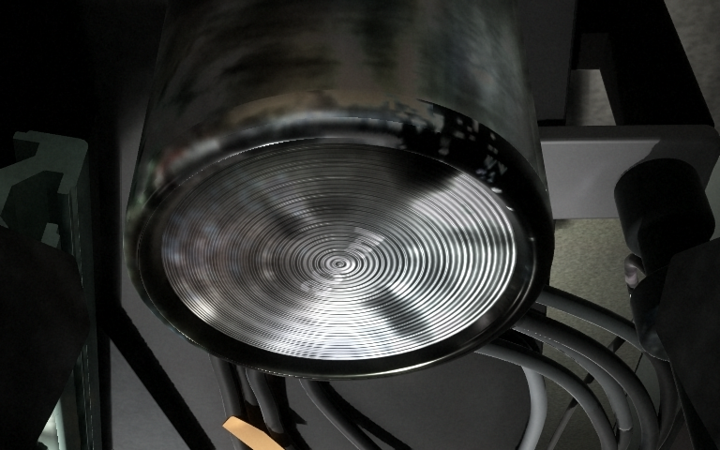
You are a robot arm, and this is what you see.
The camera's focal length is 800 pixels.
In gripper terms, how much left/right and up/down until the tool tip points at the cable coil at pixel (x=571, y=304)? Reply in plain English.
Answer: 60 mm to the right and 82 mm down to line up with the cable coil at pixel (x=571, y=304).
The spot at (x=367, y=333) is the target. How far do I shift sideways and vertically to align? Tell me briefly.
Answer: Approximately 0 mm to the left and 18 mm down.
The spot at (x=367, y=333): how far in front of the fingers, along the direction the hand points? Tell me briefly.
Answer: Looks like 13 mm.
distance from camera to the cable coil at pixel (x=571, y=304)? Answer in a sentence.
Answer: I'd estimate 235 mm.
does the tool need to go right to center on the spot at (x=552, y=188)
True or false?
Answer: True.
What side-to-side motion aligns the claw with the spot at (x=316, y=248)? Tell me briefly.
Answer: About 8 mm to the left.
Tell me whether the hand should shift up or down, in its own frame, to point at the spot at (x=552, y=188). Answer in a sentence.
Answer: To aim directly at the spot at (x=552, y=188), the end effector must shift, in its own frame, down.
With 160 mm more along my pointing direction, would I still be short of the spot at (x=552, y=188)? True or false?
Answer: False.
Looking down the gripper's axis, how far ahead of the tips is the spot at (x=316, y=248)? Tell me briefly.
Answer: About 7 mm along the axis.
